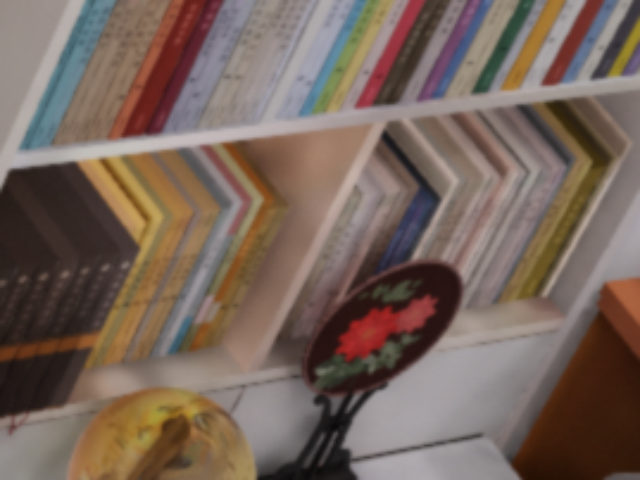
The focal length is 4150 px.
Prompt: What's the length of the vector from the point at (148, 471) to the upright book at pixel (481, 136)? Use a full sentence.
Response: A string stretched from the point at (148, 471) to the upright book at pixel (481, 136) would measure 63 cm.

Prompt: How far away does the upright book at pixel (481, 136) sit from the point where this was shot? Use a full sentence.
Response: The distance from the camera to the upright book at pixel (481, 136) comes out to 472 cm.

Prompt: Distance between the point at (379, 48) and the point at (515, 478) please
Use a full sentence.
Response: Taking depth into account, the point at (379, 48) and the point at (515, 478) are 84 cm apart.

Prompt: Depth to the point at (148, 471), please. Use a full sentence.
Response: The point at (148, 471) appears at a camera distance of 435 cm.

